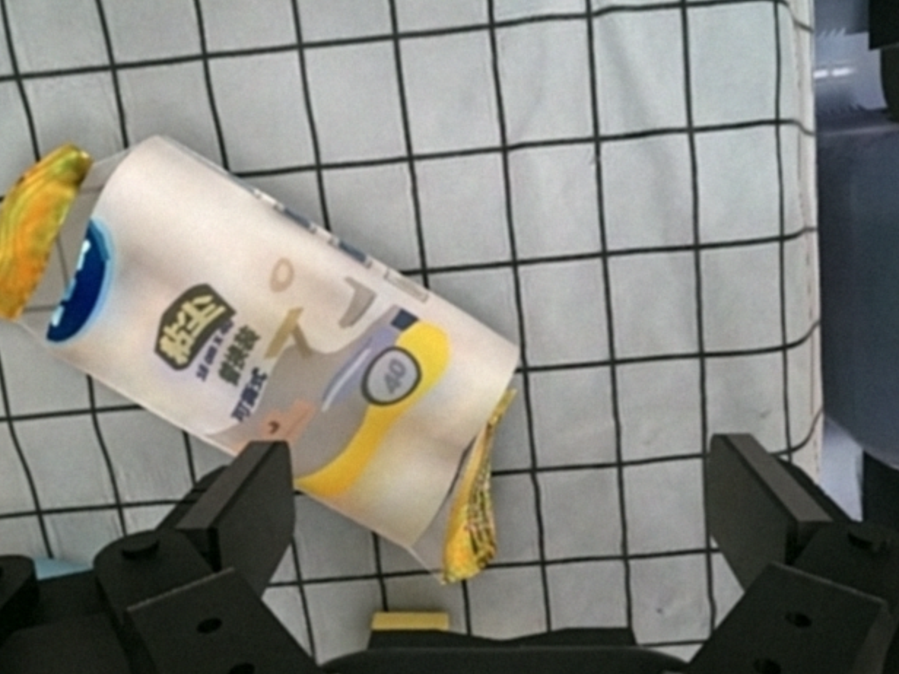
[request] Can the hand, opened 6.4 cm, get around the white package near (378, 385)?
[reply] no
[request] In the real world, how long is the white package near (378, 385)? Roughly is fine.
[reply] 21 cm
[request] How far off is the white package near (378, 385) from whoever took this picture? Roughly is fine.
[reply] 25 cm
